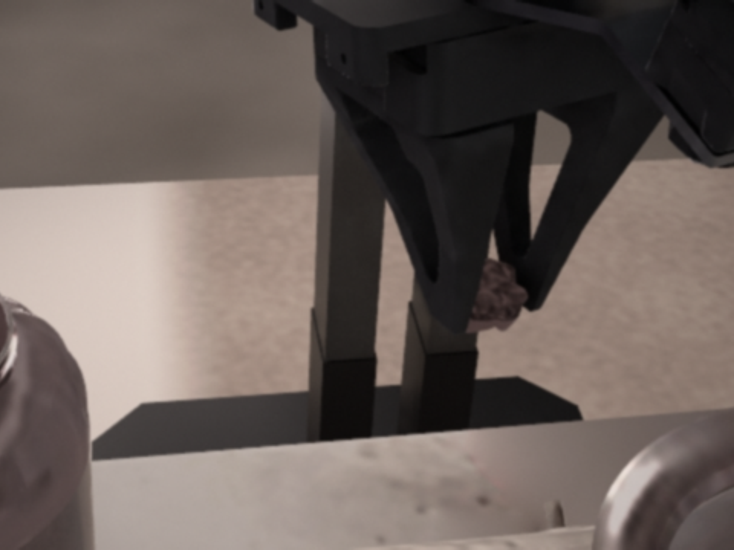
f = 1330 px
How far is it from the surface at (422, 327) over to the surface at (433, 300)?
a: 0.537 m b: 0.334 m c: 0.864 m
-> c
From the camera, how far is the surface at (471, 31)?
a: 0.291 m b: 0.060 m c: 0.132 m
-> a
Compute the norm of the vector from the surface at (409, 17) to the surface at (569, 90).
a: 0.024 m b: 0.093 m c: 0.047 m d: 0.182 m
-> c
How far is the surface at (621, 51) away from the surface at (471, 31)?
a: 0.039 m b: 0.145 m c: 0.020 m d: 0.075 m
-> a
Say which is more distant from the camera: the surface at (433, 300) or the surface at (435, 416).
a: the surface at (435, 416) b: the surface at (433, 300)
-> a
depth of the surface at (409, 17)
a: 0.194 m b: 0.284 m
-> b
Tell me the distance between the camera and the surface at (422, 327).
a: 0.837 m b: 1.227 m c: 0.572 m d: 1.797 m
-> b
